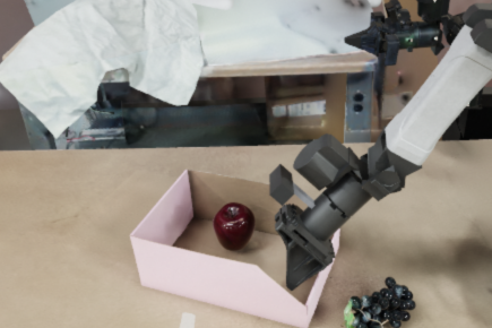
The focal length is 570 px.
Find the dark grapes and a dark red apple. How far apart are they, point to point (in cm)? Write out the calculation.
Dark grapes: at (390, 298), depth ≈ 88.5 cm
Dark red apple: at (229, 222), depth ≈ 103.1 cm
Difference in the image plane ≈ 27.2 cm
Depth difference = 103.1 - 88.5 = 14.6 cm
Distance = sqrt(difference in the image plane^2 + depth difference^2) = sqrt(27.2^2 + 14.6^2) = 30.9 cm
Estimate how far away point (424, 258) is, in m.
1.03
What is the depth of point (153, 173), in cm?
132.3
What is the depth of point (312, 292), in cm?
90.6
